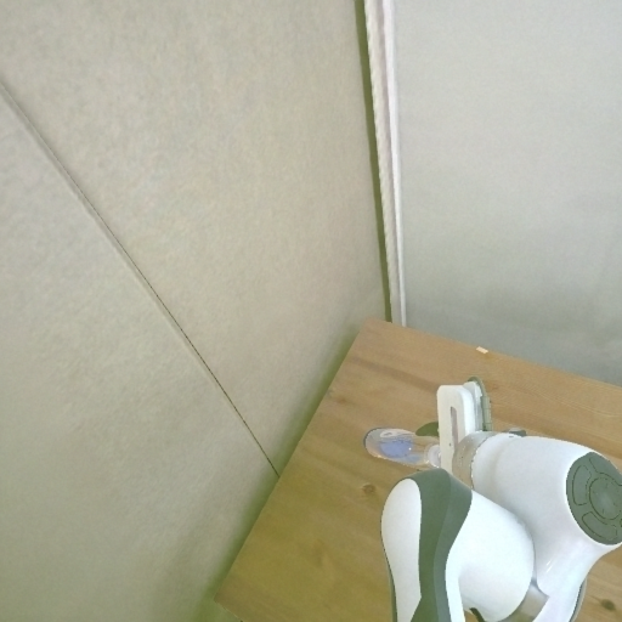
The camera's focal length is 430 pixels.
- Find the distance between the dish soap bottle @ (416, 446) and the camera. Reply in plain English.
- The dish soap bottle @ (416, 446) has a depth from the camera of 659mm.
- Check which of the surface at (570, 385) and the surface at (310, 394) is farther from the camera. Reply in plain English.
- Comparing the surface at (570, 385) with the surface at (310, 394), the object at greater depth is the surface at (310, 394).
- Is it the case that the surface at (345, 441) lies farther from the camera than the surface at (519, 299)?
- no
- The surface at (103, 488) is how far from the camera? Reply in plain English.
- The camera's distance to the surface at (103, 488) comes out to 558mm.
- If I'm looking through this camera, how far away is the surface at (267, 558)? Reply in plain English.
- The depth of the surface at (267, 558) is 858mm.
- From where this photo was taken, how far away is the surface at (64, 442)? Reply in plain English.
- From the lens, the surface at (64, 442) is about 491mm away.
- For the log: distance between the surface at (310, 394) and the dish soap bottle @ (416, 446)? Reply in plain English.
- The dish soap bottle @ (416, 446) lies at a distance from the surface at (310, 394) of about 502mm.
- how far is the surface at (519, 299) from the surface at (64, 442) in real life
Reply in plain English.
- The straight-line distance between the surface at (64, 442) and the surface at (519, 299) is 1194mm.
